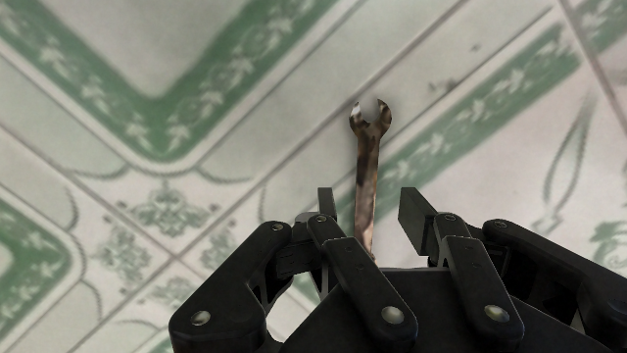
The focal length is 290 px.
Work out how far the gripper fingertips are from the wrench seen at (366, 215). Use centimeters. 3.0 centimeters
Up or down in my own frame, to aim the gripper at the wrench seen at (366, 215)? Down
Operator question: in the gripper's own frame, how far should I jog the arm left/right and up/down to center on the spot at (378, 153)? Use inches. Right 0.4 inches / up 0.9 inches
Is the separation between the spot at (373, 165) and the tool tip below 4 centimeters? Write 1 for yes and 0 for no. 1
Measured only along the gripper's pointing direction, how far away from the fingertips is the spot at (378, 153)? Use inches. 0.8 inches
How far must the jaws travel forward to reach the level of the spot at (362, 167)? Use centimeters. 2.1 centimeters
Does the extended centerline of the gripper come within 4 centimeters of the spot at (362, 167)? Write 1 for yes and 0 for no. 1
